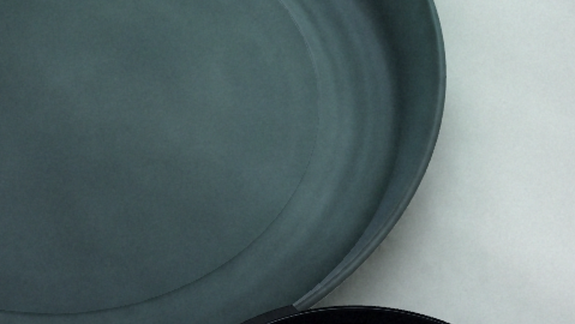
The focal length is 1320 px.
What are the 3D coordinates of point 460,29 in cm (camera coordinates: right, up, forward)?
(6.4, 4.9, 49.0)

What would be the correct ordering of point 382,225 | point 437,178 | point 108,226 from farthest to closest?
point 437,178
point 108,226
point 382,225

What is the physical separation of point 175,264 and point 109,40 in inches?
3.75

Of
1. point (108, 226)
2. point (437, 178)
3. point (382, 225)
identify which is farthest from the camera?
point (437, 178)

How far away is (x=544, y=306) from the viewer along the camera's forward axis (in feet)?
1.39

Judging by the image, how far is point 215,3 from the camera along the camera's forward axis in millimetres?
480

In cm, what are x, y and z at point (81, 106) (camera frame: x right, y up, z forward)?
(-7.0, 1.9, 44.9)

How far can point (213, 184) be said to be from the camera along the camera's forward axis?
1.422ft

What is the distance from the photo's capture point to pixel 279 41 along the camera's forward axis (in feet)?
1.54

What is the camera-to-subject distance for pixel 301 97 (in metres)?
0.46

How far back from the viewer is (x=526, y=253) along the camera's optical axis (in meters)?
0.44

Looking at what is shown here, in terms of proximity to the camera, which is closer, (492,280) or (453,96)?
(492,280)

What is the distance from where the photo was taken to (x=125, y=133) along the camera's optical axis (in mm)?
443

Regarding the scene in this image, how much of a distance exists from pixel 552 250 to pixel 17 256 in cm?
17.4

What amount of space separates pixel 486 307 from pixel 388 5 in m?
0.12

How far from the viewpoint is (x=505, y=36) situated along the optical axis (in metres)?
0.49

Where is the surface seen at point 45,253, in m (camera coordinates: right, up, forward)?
(-0.076, -0.029, 0.415)

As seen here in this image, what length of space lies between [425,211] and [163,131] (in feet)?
0.30

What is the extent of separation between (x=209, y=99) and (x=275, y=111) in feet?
0.08

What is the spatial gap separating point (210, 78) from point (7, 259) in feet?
0.32

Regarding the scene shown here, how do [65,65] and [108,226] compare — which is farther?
[65,65]

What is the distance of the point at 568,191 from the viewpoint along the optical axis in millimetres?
451

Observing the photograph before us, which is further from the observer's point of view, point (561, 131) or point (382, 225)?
point (561, 131)
